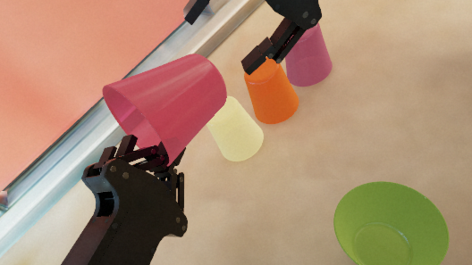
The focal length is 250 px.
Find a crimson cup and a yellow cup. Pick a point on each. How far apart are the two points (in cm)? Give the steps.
Crimson cup: pixel (191, 93), depth ≈ 18.7 cm
Yellow cup: pixel (225, 130), depth ≈ 33.6 cm
Gap in the image plane ≈ 2.3 cm
Depth gap = 33.6 − 18.7 = 14.9 cm
Distance = √(gap in the image plane² + depth gap²) = √(2.3² + 14.9²) = 15.1 cm
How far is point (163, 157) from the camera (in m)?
0.201
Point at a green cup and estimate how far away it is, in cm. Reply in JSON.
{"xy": [381, 225], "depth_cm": 26.2}
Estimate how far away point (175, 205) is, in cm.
20.0
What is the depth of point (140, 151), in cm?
18.2
